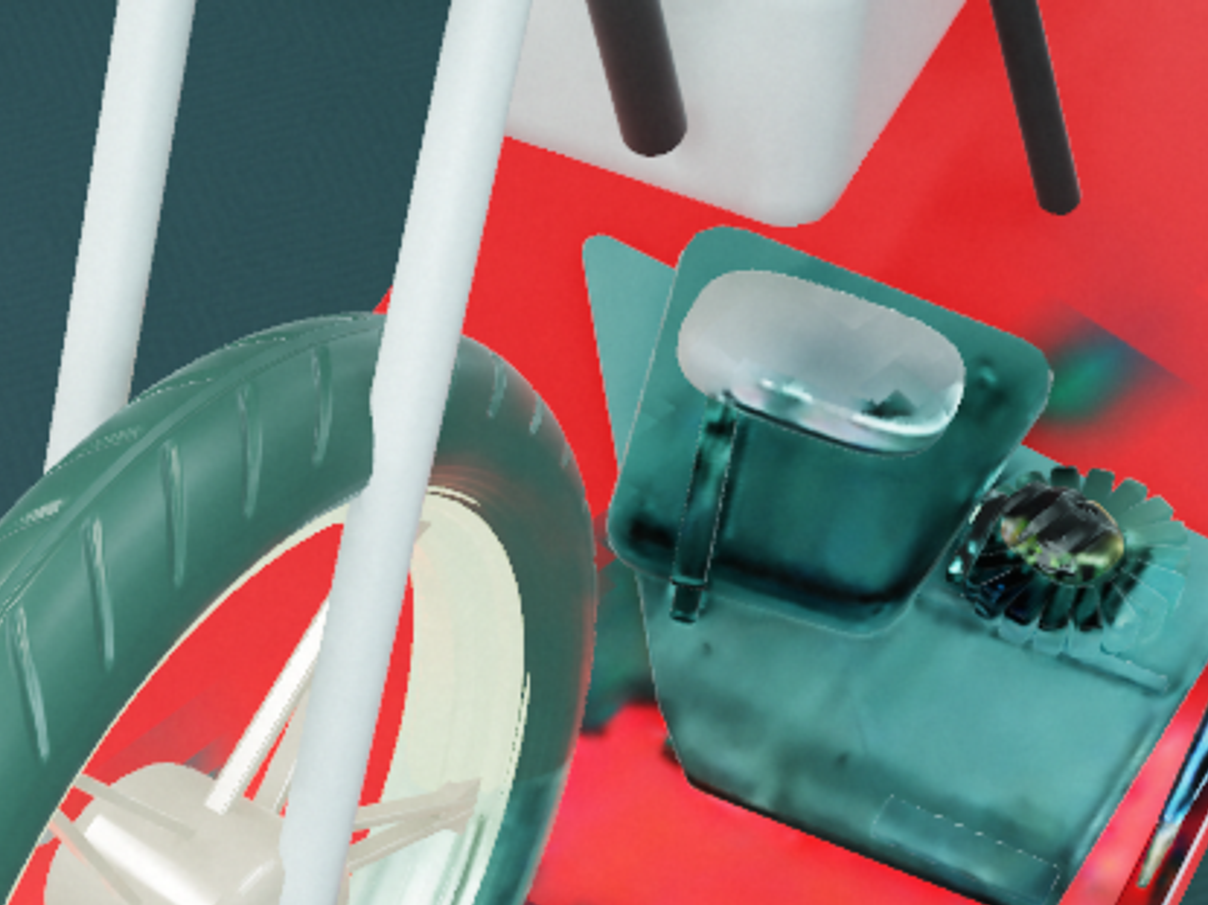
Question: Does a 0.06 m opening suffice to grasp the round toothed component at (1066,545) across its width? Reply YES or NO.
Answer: NO

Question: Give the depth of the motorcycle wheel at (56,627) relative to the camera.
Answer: 1.52 m

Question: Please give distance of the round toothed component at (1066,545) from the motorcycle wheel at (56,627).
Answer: 0.88 m

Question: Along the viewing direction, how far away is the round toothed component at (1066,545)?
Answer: 2.19 m

